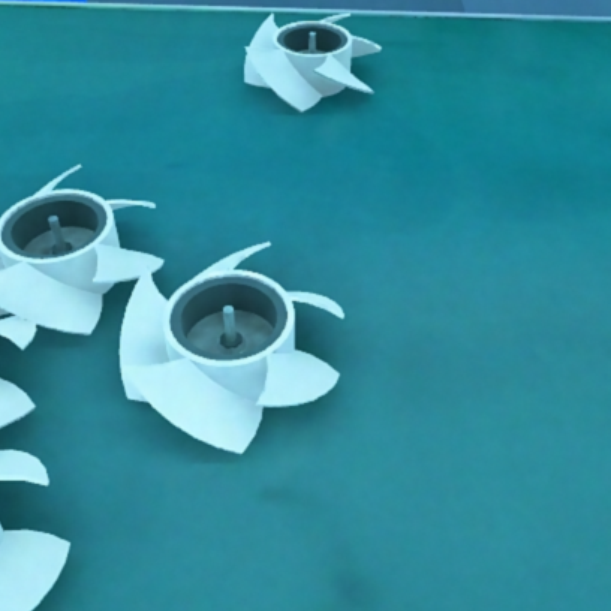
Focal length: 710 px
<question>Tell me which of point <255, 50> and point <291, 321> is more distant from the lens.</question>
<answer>point <255, 50></answer>
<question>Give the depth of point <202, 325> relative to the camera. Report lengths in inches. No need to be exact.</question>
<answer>6 in</answer>
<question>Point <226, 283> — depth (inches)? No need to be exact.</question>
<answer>6 in</answer>
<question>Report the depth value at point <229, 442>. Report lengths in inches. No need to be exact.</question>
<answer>5 in</answer>
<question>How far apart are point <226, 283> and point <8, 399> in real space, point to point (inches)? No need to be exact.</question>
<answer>2 in</answer>
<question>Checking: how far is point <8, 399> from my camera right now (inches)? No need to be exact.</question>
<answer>5 in</answer>
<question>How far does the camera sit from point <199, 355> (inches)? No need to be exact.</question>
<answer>5 in</answer>
